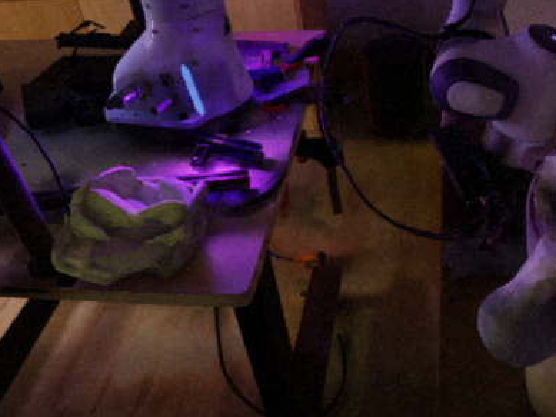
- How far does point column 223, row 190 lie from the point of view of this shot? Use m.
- 0.83 metres.
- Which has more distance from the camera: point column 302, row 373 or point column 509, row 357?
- Point column 302, row 373.
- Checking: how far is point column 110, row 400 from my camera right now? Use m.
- 1.55 metres.
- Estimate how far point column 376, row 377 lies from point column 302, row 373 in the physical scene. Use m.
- 0.19 metres.
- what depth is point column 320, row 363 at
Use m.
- 1.41 metres.
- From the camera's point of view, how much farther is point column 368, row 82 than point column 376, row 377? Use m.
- 0.65 metres.
